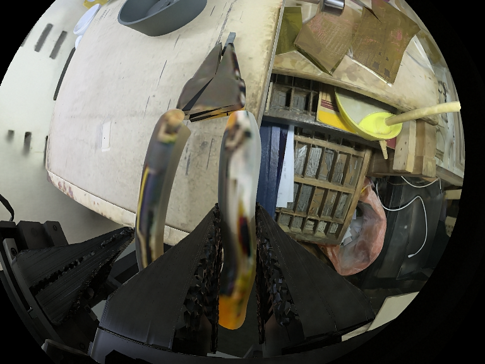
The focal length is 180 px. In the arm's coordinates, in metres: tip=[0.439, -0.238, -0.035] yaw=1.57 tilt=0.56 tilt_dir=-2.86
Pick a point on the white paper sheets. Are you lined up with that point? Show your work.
White paper sheets: pixel (286, 181)
Where the gripper would land: (242, 206)
Error right in the picture ~ 0.059 m
Error up in the picture ~ 0.001 m
Picture right, in the arm's axes = (cos(yaw), sin(yaw)) = (cos(1.57), sin(1.57)) = (0.001, 1.000)
Picture up, in the arm's axes = (-sin(yaw), cos(yaw)) = (-1.000, 0.001)
Move = error right * picture right + error up * picture up = 0.059 * (0.001, 1.000) + 0.001 * (-1.000, 0.001) = (-0.001, 0.059) m
New position = tip + move = (0.439, -0.238) + (-0.001, 0.059) = (0.438, -0.179) m
Distance to move = sqrt((-0.001)**2 + 0.059**2) = 0.059 m
Lined up (within 0.02 m)? 0.059 >= 0.02, so no
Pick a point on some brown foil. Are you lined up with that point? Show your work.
Brown foil: pixel (379, 54)
Where the gripper would land: (242, 206)
Error right in the picture ~ 0.199 m
Error up in the picture ~ 0.212 m
Picture right, in the arm's axes = (cos(yaw), sin(yaw)) = (cos(1.57), sin(1.57)) = (0.001, 1.000)
Picture up, in the arm's axes = (-sin(yaw), cos(yaw)) = (-1.000, 0.001)
Move = error right * picture right + error up * picture up = 0.199 * (0.001, 1.000) + 0.212 * (-1.000, 0.001) = (-0.212, 0.199) m
New position = tip + move = (0.439, -0.238) + (-0.212, 0.199) = (0.227, -0.039) m
Distance to move = sqrt((-0.212)**2 + 0.199**2) = 0.291 m
Lined up (within 0.02 m)? 0.291 >= 0.02, so no
